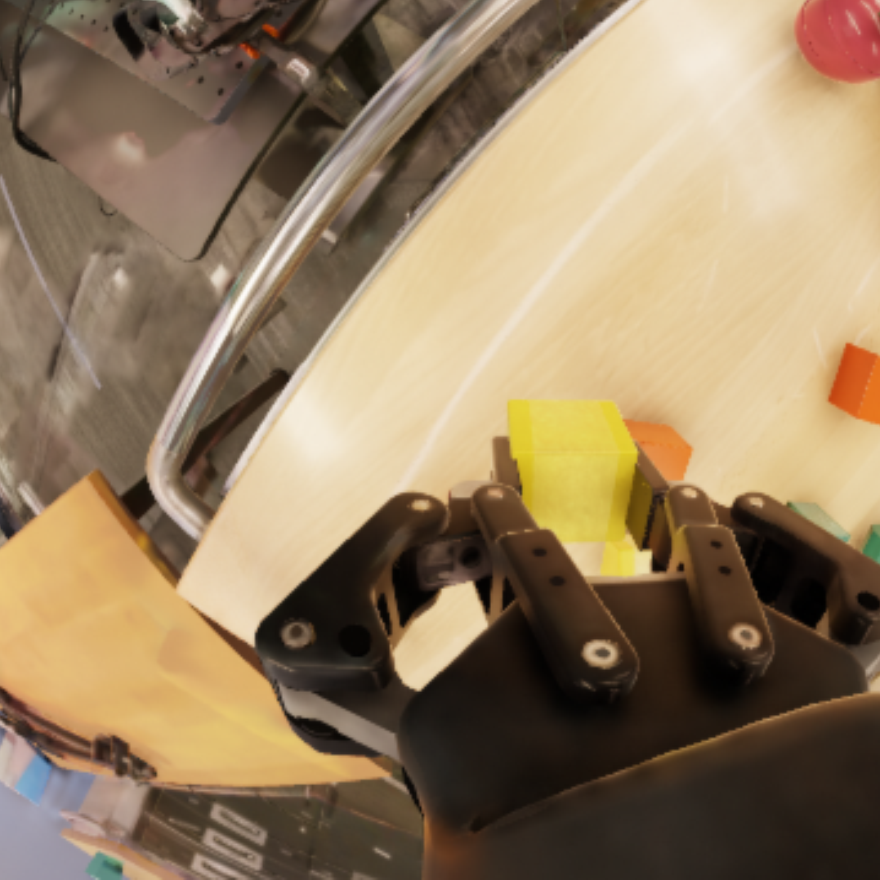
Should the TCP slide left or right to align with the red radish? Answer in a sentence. For alignment with the red radish, the direction of travel is right.
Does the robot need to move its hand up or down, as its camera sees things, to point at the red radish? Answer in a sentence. As shown by the wrist cam, the gripper reaches the red radish in aim by moving up.
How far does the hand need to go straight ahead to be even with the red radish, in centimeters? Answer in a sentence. Moving straight along its axis, the tool tip reaches the level of the red radish after 2.0 centimeters.
